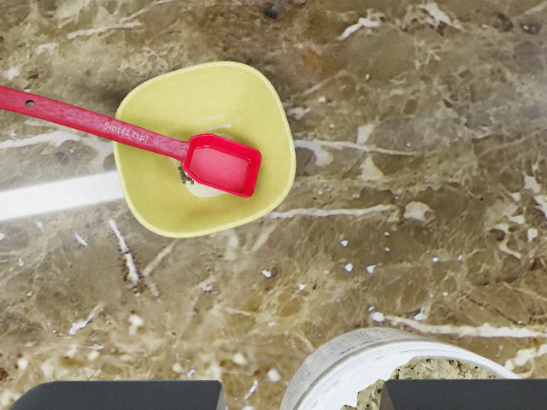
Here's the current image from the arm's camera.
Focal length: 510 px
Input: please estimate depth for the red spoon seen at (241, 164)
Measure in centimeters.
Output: 29.8 cm
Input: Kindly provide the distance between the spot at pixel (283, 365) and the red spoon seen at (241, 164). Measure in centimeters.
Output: 11.6 cm
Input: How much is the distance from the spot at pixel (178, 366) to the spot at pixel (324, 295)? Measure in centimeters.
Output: 9.1 cm
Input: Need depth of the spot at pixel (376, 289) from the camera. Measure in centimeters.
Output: 28.9 cm
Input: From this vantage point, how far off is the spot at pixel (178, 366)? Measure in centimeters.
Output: 28.3 cm
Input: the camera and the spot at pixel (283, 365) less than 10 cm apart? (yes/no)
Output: no
